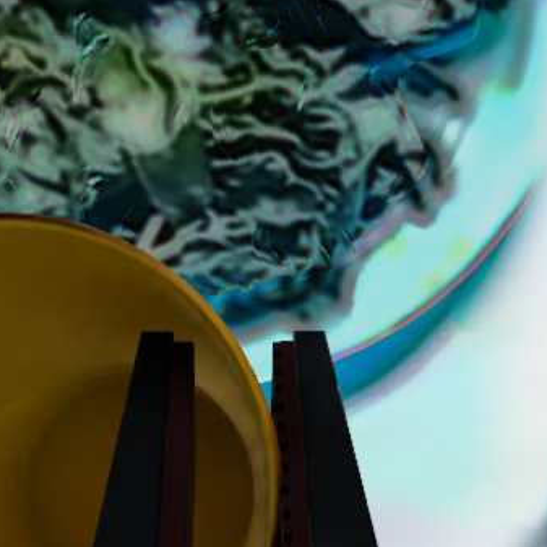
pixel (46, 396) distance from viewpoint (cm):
25.1
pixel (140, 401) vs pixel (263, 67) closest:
pixel (140, 401)
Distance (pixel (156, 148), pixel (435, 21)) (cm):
8.9
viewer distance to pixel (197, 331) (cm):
17.2
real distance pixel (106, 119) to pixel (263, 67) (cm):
4.8
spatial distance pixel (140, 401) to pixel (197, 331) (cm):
1.7
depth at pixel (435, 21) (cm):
34.9
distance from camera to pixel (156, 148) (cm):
33.6
